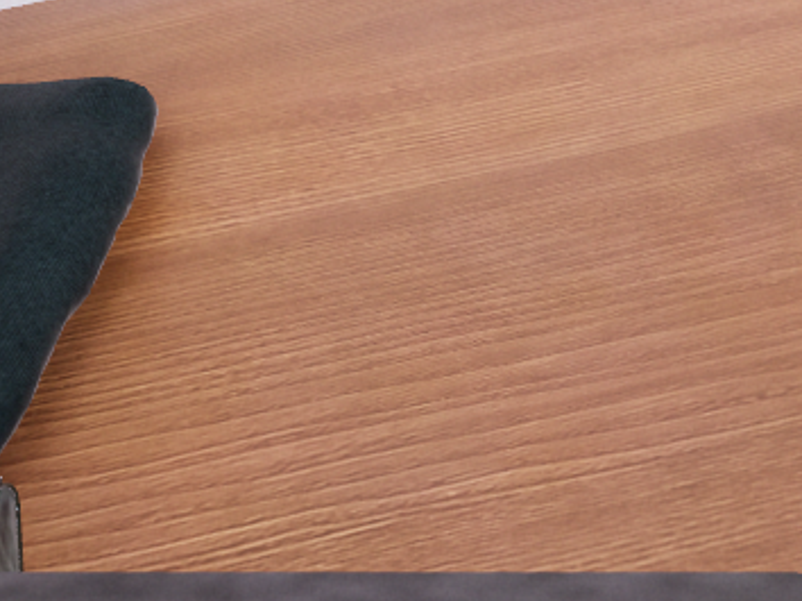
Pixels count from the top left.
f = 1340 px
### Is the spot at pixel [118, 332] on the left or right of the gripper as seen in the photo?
Left

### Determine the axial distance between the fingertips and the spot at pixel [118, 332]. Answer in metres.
About 0.20 meters

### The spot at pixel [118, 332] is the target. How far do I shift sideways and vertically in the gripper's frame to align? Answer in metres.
0.08 meters left / 0.03 meters down

